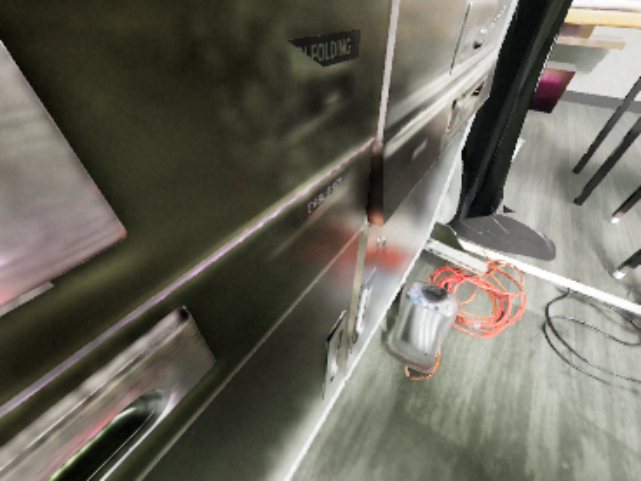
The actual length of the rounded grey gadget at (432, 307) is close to 26.2 centimetres.
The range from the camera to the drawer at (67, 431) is 8.4 centimetres.
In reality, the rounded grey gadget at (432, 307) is 14.7 centimetres wide.
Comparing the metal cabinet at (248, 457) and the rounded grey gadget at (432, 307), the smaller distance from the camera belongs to the metal cabinet.
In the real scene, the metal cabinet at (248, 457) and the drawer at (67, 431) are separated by 21.8 centimetres, point to point.
